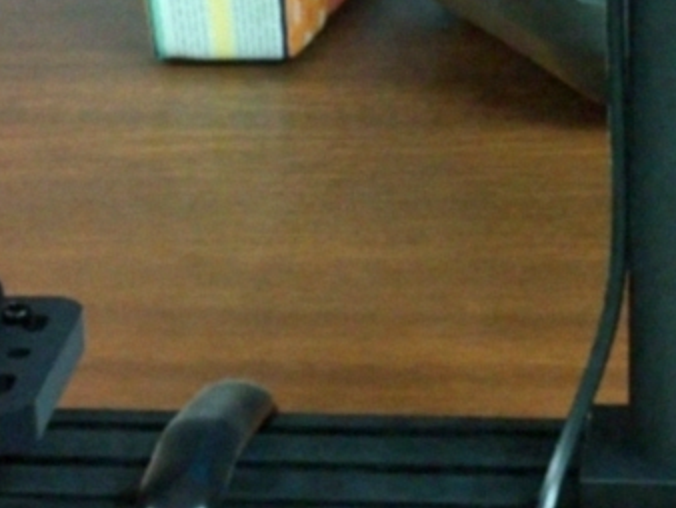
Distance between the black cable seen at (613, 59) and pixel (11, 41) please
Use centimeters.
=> 49.0
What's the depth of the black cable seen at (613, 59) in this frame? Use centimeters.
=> 63.9
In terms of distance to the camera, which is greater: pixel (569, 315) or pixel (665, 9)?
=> pixel (569, 315)
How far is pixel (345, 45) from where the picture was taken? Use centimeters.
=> 107.1
